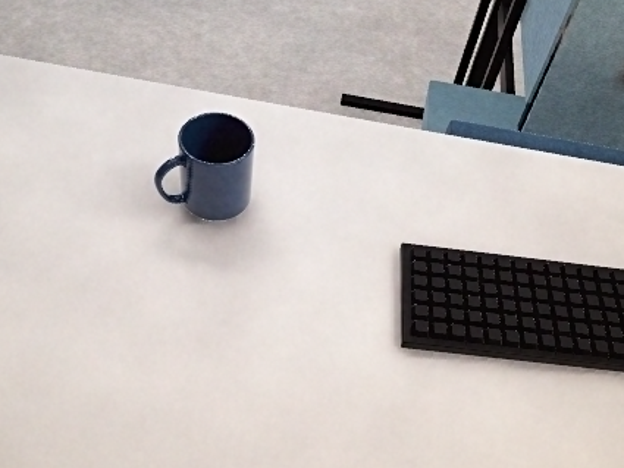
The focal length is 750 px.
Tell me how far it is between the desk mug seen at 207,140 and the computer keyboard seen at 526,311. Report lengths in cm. 39.4 centimeters
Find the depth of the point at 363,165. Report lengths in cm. 92.7 centimeters
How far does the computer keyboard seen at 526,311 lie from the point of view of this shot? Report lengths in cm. 79.1 centimeters
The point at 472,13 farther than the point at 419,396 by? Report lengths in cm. 166.5 centimeters
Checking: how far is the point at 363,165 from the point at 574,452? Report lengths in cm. 40.8 centimeters
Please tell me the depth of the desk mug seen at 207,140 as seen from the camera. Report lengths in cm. 84.4 centimeters
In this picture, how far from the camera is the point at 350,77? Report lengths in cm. 214.3 centimeters
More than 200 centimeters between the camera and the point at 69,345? no
